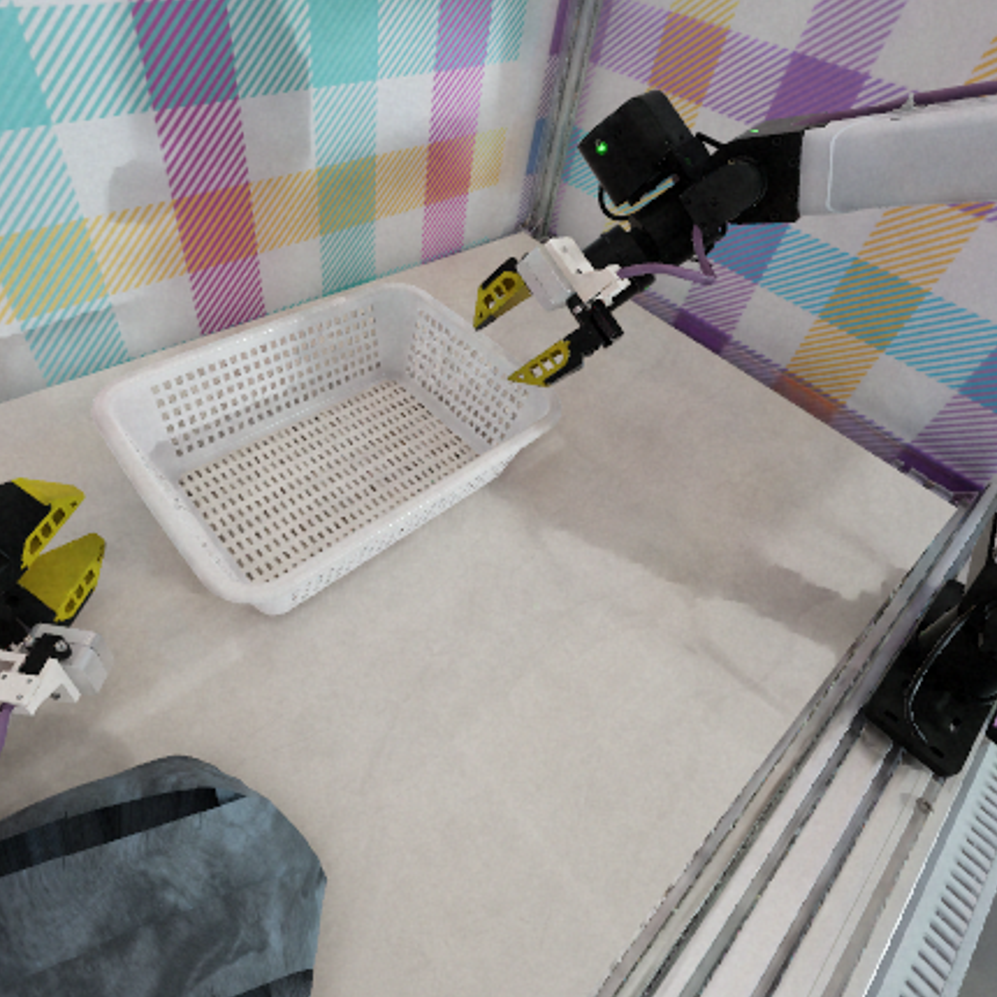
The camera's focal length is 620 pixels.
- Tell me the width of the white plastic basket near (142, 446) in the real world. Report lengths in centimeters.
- 25.1 centimeters
